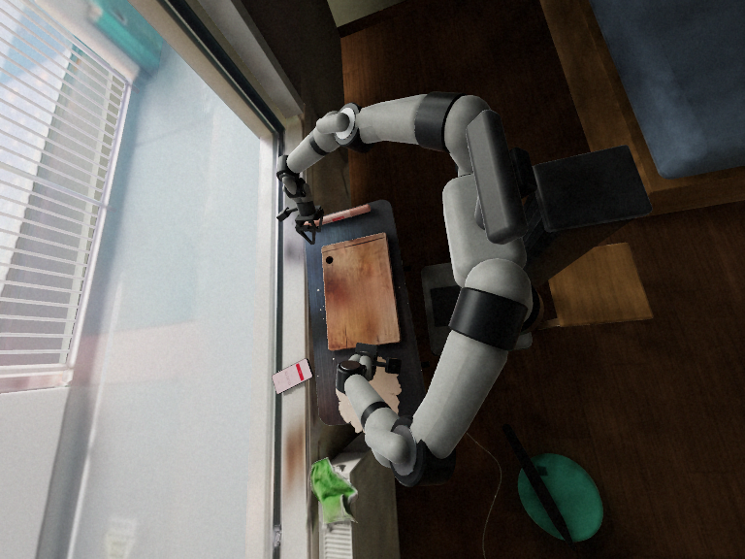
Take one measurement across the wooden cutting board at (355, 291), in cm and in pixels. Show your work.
Real size ~ 26.3 cm
Edge pixels: (325, 296), (393, 287)
Size in the image = sqrt((393 - 325)**2 + (296 - 287)**2) = 69 px
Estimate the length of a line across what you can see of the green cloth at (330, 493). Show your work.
Real size ~ 12.0 cm
Edge pixels: (317, 498), (353, 486)
Size in the image = sqrt((353 - 317)**2 + (498 - 486)**2) = 38 px
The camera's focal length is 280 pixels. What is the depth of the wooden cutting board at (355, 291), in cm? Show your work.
Depth = focal length * real size / size in the image = 280 * 26.3 / 69 = 106.7 cm
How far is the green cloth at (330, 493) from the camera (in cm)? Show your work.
Depth = focal length * real size / size in the image = 280 * 12.0 / 38 = 88.4 cm
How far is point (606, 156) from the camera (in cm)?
40.0
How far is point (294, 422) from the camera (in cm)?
98.1
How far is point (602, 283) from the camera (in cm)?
106.0
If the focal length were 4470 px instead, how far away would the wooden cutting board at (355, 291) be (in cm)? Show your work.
Depth = focal length * real size / size in the image = 4470 * 26.3 / 69 = 1703.8 cm
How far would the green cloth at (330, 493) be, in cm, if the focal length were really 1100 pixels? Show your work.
Depth = focal length * real size / size in the image = 1100 * 12.0 / 38 = 347.4 cm
